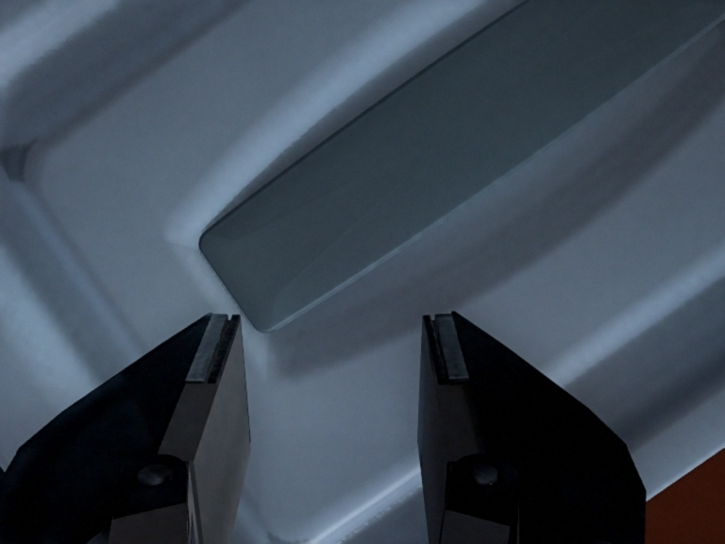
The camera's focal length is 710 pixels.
<question>Distance of point (484, 198) from the lens? (in cm) Digits only.</question>
<answer>15.2</answer>
<question>Depth reading at point (341, 266)? (in cm) Digits only.</question>
<answer>15.0</answer>
<question>Give me the depth of point (483, 40). (in cm) Digits only.</question>
<answer>14.9</answer>
<question>i need the depth for point (452, 328)
(in cm) Digits only.</question>
<answer>11.4</answer>
<question>Camera distance of point (553, 110)? (in cm) Digits only.</question>
<answer>14.9</answer>
